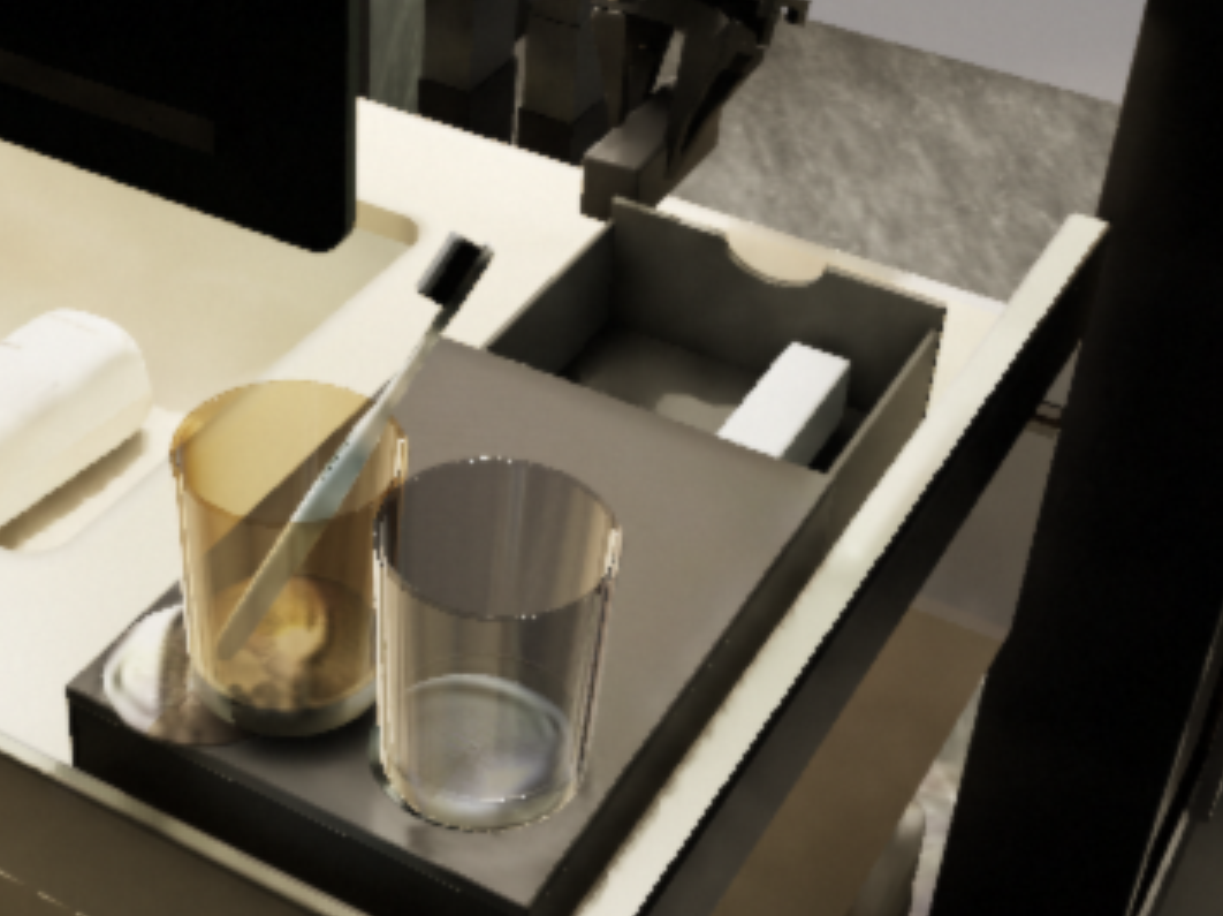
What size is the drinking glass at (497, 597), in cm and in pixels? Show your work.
Physical size ≈ 11.7 cm
Opposite edges: (497, 456), (497, 828)
Apparent size = 828 − 456 = 372 px
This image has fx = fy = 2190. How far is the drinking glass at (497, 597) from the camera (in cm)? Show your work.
Depth = focal length × physical size ÷ apparent size = 2190 × 11.7 ÷ 372 = 68.9 cm
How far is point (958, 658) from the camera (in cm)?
118.4
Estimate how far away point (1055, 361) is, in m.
1.036
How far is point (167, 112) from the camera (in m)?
0.570
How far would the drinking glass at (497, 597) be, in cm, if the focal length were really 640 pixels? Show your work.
Depth = focal length × physical size ÷ apparent size = 640 × 11.7 ÷ 372 = 20.1 cm
